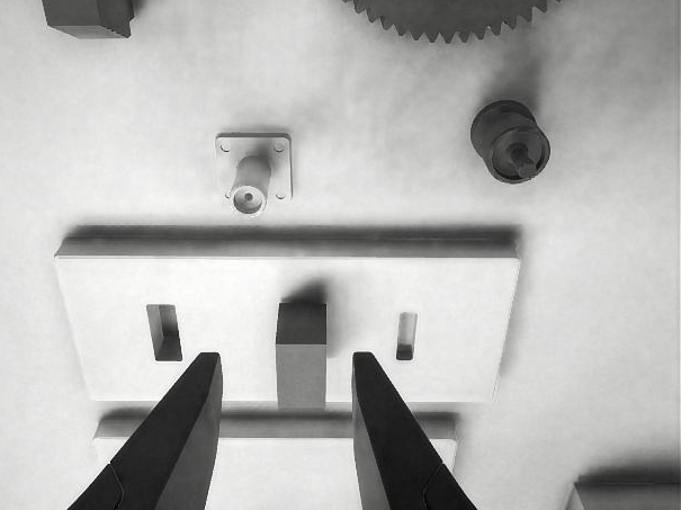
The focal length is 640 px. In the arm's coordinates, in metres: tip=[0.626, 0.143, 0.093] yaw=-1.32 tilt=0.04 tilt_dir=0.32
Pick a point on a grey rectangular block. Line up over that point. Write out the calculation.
Grey rectangular block: at (301, 343)
Where the gripper would land: (292, 289)
Offset right in the picture ≈ 0.002 m
Offset up in the picture ≈ -0.004 m
Picture right, in the arm's axes = (cos(yaw), sin(yaw)) = (cos(-1.32), sin(-1.32)) = (0.248, -0.969)
Picture up, in the arm's axes = (-sin(yaw), cos(yaw)) = (0.969, 0.248)
Move = offset right × picture right + offset up × picture up = 0.002 × (0.248, -0.969) + (-0.004) × (0.969, 0.248) = (-0.003, -0.003) m
Target = tip + move = (0.626, 0.143) + (-0.003, -0.003) = (0.623, 0.140) m
Length of the move = √((-0.003)² + (-0.003)²) = 0.004 m
Lined up already (within 0.02 m)? 0.004 < 0.02, so yes
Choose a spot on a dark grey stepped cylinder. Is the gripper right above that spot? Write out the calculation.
Dark grey stepped cylinder: at (512, 148)
Where the gripper would land: (292, 289)
Offset right in the picture ≈ 0.048 m
Offset up in the picture ≈ 0.041 m
Picture right, in the arm's axes = (cos(yaw), sin(yaw)) = (cos(-1.32), sin(-1.32)) = (0.248, -0.969)
Picture up, in the arm's axes = (-sin(yaw), cos(yaw)) = (0.969, 0.248)
Move = offset right × picture right + offset up × picture up = 0.048 × (0.248, -0.969) + 0.041 × (0.969, 0.248) = (0.052, -0.036) m
Target = tip + move = (0.626, 0.143) + (0.052, -0.036) = (0.678, 0.107) m
Length of the move = √(0.052² + (-0.036)²) = 0.063 m
Lined up (within 0.02 m)? 0.063 ≥ 0.02, so no
